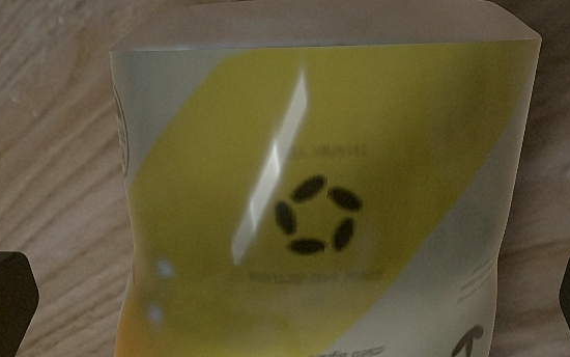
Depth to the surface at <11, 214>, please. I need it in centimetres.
Looks like 17 centimeters.
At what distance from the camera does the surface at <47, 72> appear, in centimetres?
It's about 15 centimeters away.
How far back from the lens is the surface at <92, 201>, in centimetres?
The camera is 15 centimeters from the surface at <92, 201>.
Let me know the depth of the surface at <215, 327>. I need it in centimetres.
Roughly 6 centimeters from the viewpoint.
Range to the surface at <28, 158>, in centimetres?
About 16 centimeters from the camera.
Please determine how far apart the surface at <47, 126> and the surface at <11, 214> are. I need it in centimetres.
Estimated: 4 centimeters.
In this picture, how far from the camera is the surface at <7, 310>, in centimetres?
Around 7 centimeters.
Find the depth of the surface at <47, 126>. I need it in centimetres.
About 15 centimeters.
